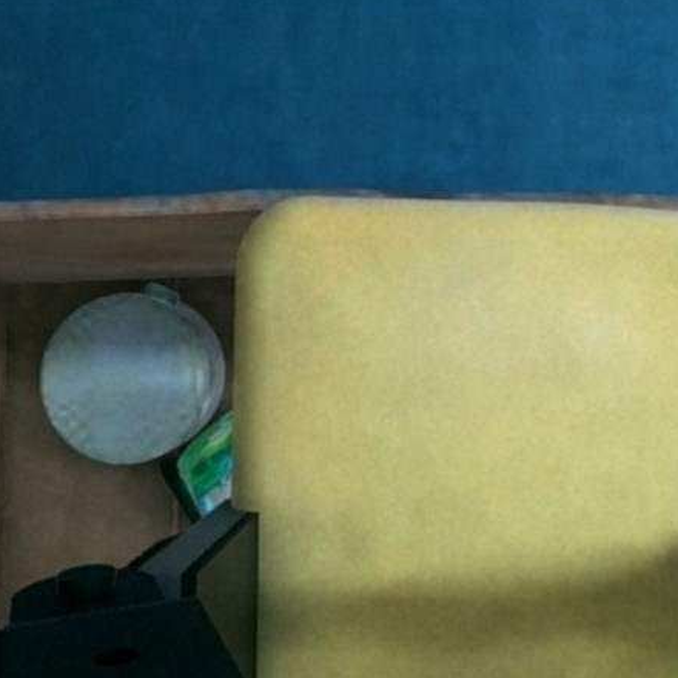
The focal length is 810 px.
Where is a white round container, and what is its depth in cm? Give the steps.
Location: (119, 345)
Edges: (94, 300), (169, 451)
Span in pixels = √((169 − 94)² + (451 − 300)²) = 169 px
Actual span ≈ 5.6 cm
Depth = focal length × actual span ÷ span in pixels = 810 × 5.6 ÷ 169 = 26.8 cm
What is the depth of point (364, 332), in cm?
10.7
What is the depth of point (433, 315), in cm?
10.8
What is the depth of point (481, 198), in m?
0.14
